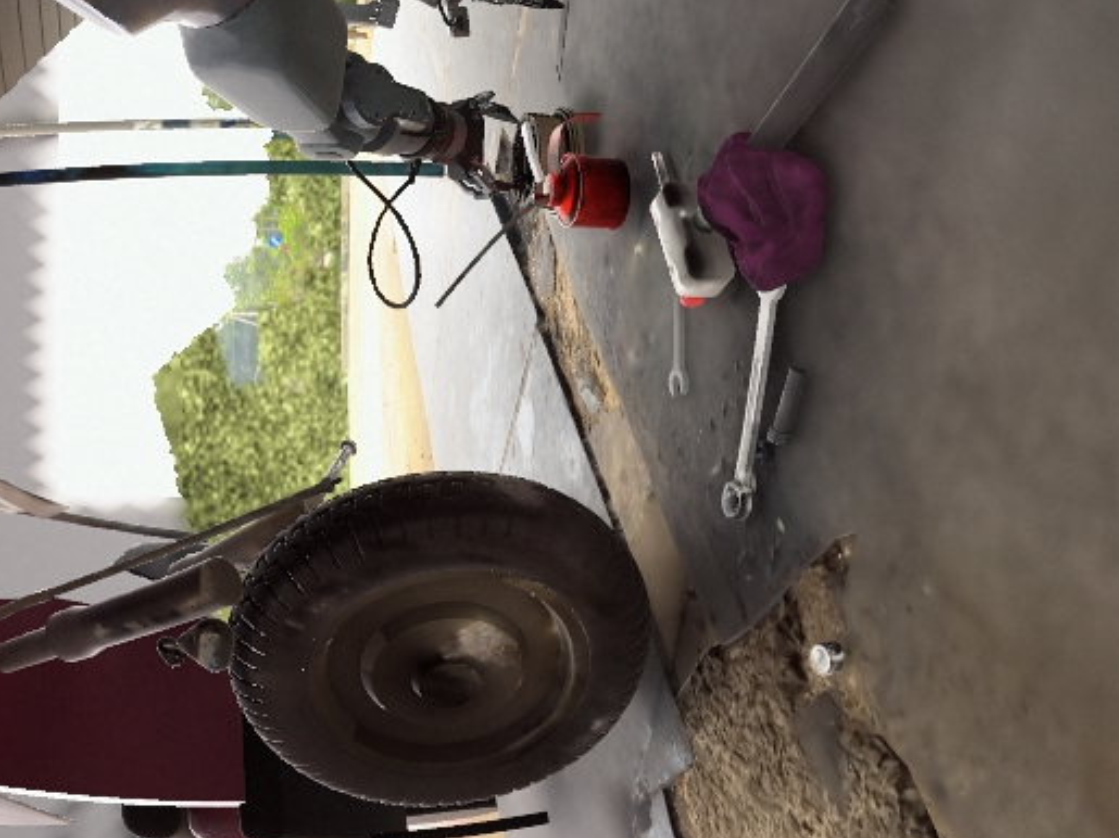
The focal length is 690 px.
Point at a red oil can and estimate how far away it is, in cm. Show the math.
Location: (594, 185)
Edges: (550, 171), (627, 171)
Size in the image = 627 − 550 = 77 px
Actual size ≈ 8.6 cm
Distance from the camera = focal length × actual size ÷ size in the image = 690 × 8.6 ÷ 77 = 77.1 cm
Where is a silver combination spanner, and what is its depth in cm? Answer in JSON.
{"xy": [737, 483], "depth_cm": 50.2}
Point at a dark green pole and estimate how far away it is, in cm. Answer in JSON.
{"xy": [183, 166], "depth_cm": 162.4}
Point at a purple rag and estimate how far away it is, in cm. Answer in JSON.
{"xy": [755, 200], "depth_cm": 46.2}
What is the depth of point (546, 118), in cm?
83.7
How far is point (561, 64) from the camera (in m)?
0.93
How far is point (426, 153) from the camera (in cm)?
67.8
